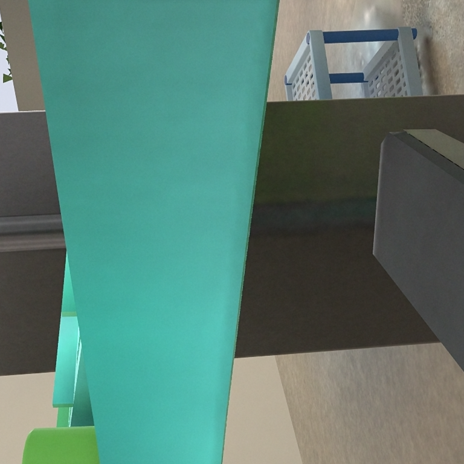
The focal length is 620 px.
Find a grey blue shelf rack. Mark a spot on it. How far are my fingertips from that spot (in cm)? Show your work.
Where the fingertips would meet: pixel (150, 195), depth ≈ 7.7 cm
Grey blue shelf rack: pixel (394, 43), depth ≈ 120.1 cm
Forward = object depth − fingertip depth = 120.1 − 7.7 = 112.4 cm
Right of the fingertips ≈ 40.8 cm
Down from the fingertips ≈ -36.0 cm
Distance = √(forward² + right² + down²) = √(112.4² + 40.8² + (-36.0)²) = 124.9 cm
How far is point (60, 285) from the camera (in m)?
0.42
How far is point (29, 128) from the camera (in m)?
0.48
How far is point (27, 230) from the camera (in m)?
0.40
